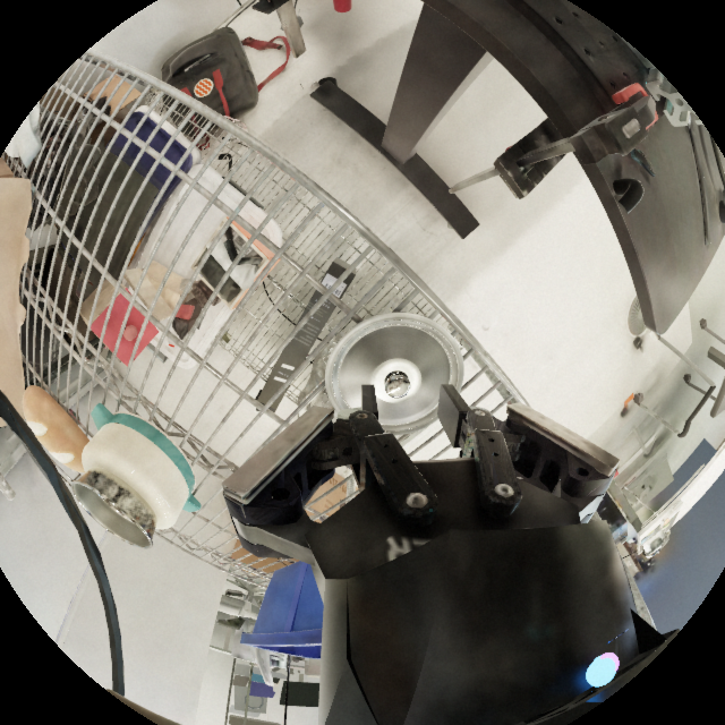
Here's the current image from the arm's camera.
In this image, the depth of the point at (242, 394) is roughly 20.6 cm.
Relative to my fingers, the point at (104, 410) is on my left.
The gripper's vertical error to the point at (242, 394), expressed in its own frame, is 1.3 cm down.
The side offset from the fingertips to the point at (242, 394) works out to 11.8 cm to the left.
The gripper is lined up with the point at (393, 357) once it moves 0.6 cm to the left and 1.9 cm up.
